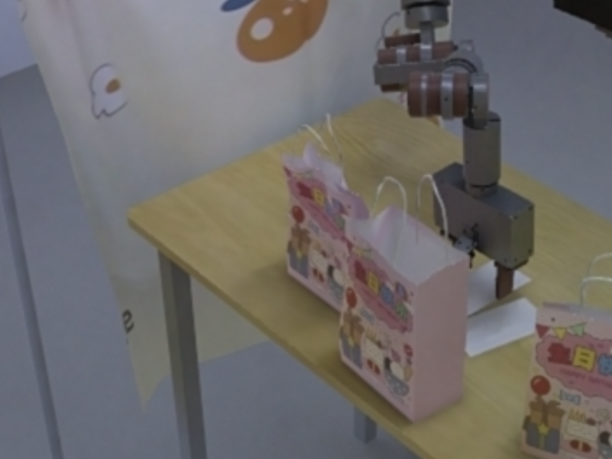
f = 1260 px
Prompt: I'd like the distance from the camera to the pink paper bag at (323, 220). Use cm.
Response: 169 cm

Prompt: Need depth of point (488, 170) from the camera. Use cm.
Response: 159 cm

Prompt: What distance separates point (269, 196) from the camera (cm)?
Response: 198 cm

Prompt: depth of point (122, 394)
Use cm.
Response: 270 cm

Prompt: Please determine how far apart the pink paper bag at (323, 220) and point (122, 394) are. Use cm.
Response: 116 cm

